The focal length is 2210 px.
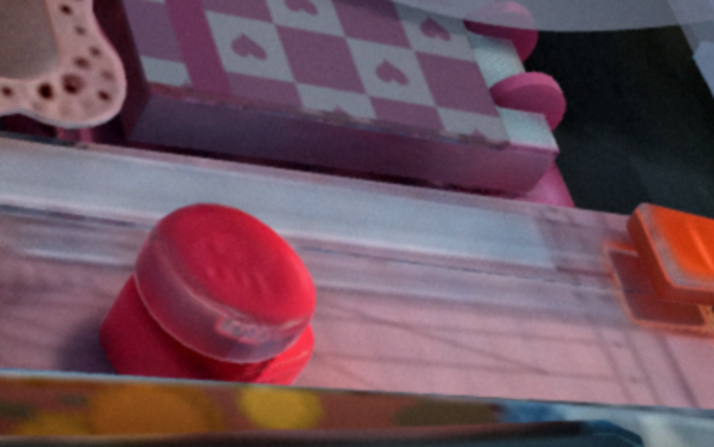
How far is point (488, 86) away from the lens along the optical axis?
1.691 feet

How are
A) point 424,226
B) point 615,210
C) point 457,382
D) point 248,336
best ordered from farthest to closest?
point 615,210
point 424,226
point 457,382
point 248,336

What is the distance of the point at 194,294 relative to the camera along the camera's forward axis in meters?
0.381

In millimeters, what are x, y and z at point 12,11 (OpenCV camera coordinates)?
(-72, -44, 460)

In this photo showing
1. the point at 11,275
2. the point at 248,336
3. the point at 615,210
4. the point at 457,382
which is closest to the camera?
the point at 248,336

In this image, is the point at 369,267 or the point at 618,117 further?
the point at 618,117

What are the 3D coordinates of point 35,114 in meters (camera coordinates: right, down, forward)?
(-0.063, -0.021, 0.431)

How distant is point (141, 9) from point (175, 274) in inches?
4.03

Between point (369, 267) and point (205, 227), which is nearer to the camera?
point (205, 227)

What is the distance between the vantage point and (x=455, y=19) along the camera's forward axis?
0.523 m

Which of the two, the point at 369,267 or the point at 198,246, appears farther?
the point at 369,267

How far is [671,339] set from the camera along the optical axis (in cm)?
49.1

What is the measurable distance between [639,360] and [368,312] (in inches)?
2.68

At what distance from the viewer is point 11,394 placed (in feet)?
1.065

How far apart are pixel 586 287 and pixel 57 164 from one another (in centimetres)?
12.6

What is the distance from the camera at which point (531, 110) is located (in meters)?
0.516

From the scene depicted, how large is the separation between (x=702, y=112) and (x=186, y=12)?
0.176 metres

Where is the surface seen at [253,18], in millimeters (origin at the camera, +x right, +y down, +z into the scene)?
(-23, -45, 485)

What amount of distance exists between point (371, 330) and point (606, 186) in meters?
0.121

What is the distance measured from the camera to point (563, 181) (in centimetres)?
53.0

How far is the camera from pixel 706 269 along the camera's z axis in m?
0.490

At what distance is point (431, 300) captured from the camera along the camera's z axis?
0.461m

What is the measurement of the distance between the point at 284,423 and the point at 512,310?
13.3 centimetres
